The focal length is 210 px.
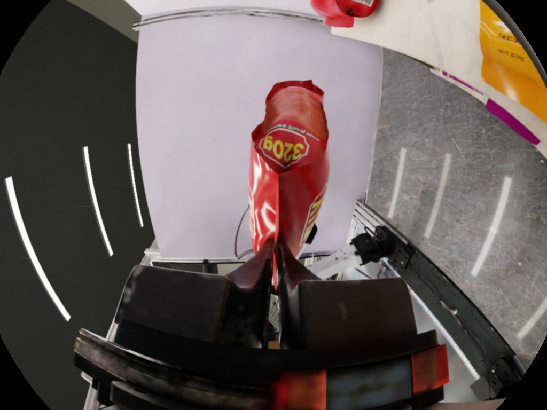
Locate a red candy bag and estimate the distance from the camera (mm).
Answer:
[287,133], 115 mm

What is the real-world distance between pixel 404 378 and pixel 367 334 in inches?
0.43

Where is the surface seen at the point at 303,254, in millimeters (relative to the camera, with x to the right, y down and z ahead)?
(146, 244, 1003)

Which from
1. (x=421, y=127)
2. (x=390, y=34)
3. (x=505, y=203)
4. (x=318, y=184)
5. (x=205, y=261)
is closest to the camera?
(x=318, y=184)

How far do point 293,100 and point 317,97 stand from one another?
0.04 meters

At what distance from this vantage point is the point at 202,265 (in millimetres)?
951

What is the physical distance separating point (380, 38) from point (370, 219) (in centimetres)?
71.4

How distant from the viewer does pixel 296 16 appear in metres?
0.53

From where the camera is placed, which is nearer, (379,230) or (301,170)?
(301,170)

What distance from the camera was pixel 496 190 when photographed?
26.1 cm

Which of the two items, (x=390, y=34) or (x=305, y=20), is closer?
(x=390, y=34)

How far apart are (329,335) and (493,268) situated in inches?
21.22

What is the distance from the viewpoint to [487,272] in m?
0.27

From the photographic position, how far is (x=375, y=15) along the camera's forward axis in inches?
6.56

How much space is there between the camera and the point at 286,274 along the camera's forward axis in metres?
0.08

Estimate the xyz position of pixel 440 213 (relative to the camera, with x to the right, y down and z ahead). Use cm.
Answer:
(44.9, 2.2, 43.7)

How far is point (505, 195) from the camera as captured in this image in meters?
0.24

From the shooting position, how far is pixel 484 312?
0.835 ft
